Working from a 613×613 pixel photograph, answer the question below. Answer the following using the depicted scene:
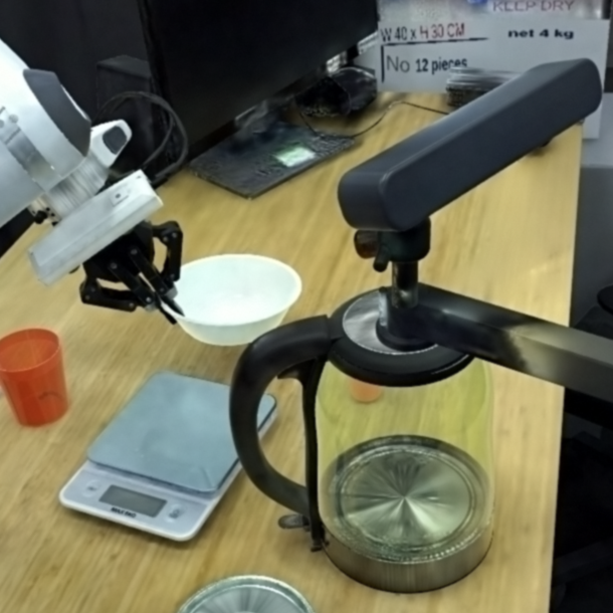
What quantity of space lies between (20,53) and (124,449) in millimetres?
1273

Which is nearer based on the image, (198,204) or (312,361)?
(312,361)

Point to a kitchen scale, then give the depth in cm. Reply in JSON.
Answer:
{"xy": [168, 494], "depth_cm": 92.3}

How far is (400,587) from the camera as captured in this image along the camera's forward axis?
32.52 inches

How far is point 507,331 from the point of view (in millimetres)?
530

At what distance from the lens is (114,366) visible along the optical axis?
1.12 meters

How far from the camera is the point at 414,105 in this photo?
1667 mm

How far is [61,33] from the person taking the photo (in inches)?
76.19

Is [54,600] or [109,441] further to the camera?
[109,441]

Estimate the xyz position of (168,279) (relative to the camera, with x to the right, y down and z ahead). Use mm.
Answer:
(-146, -28, 1037)

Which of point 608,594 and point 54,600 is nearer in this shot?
point 54,600

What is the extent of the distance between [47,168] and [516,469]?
1.680 feet

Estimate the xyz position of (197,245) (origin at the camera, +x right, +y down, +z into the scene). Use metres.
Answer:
(-0.148, -0.083, 1.338)

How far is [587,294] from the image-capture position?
72.64 inches

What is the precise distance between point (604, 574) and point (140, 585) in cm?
114.8

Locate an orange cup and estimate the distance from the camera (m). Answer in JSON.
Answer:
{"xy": [27, 359], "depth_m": 1.068}

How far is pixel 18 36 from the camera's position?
6.437 feet

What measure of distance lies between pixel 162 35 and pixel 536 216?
1.790 ft

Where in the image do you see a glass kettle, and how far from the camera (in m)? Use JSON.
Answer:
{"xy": [382, 501], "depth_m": 0.777}

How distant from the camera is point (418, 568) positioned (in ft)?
2.66
